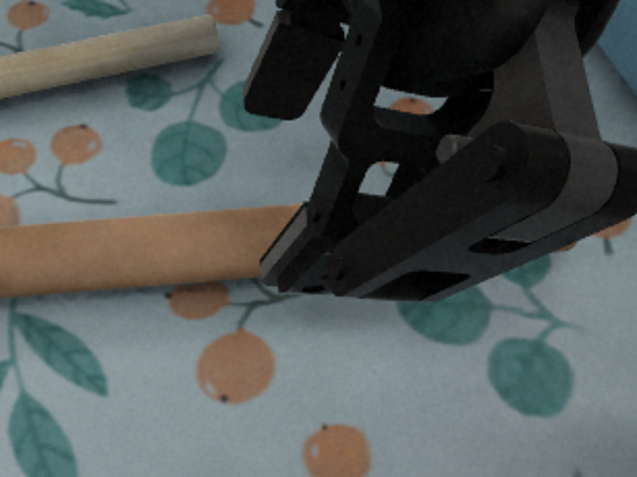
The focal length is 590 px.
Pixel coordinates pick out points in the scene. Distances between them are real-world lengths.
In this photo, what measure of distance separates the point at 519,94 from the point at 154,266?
150 millimetres

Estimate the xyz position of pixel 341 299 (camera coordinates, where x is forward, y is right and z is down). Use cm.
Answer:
(23.5, 0.9, 2.5)

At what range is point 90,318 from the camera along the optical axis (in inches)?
8.75

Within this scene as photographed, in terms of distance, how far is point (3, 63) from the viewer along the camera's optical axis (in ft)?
0.84

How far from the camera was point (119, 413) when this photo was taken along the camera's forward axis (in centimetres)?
20.6

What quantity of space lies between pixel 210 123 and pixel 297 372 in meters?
0.12

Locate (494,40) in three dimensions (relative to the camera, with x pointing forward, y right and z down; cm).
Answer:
(9.6, 2.7, -3.0)

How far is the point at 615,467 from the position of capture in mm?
213

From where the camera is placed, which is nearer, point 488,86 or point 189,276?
point 488,86

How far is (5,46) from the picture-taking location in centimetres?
28.5

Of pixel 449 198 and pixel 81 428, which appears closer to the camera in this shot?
pixel 449 198

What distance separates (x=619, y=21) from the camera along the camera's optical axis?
29.6 centimetres

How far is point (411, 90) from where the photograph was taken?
127mm

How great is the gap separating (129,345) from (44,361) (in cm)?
3.2

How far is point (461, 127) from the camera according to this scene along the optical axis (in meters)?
0.13

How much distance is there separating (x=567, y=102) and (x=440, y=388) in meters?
0.15

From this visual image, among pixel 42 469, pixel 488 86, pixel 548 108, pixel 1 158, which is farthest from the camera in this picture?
pixel 1 158
